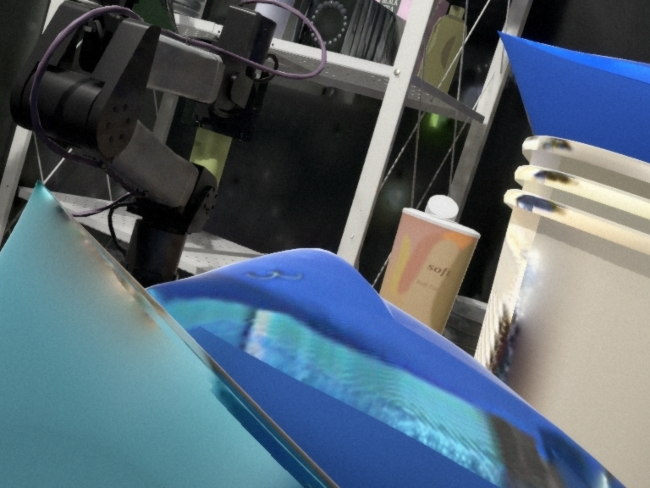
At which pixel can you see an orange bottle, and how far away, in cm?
(433, 239), 92.6 cm

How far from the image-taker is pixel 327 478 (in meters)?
0.420

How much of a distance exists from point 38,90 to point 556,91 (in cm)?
45.8

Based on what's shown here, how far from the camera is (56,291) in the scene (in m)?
0.434

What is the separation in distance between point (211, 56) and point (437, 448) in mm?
566

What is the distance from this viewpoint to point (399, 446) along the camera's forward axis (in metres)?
0.468

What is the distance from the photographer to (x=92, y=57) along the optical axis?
77.1cm

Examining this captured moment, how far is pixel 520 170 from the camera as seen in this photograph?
0.758 metres

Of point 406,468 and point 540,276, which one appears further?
point 540,276

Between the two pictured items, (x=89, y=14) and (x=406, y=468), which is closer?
(x=406, y=468)

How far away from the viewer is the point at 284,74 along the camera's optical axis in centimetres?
98.7

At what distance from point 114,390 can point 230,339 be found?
9.4 centimetres

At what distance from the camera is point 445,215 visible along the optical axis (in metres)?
0.973

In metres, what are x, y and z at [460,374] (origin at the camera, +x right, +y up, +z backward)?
(0.088, -0.085, -0.536)

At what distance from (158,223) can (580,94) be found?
1.610 ft

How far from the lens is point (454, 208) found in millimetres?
984

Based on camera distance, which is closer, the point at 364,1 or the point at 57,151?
the point at 57,151

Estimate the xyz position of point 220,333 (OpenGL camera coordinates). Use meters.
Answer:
(-0.063, -0.054, -0.501)
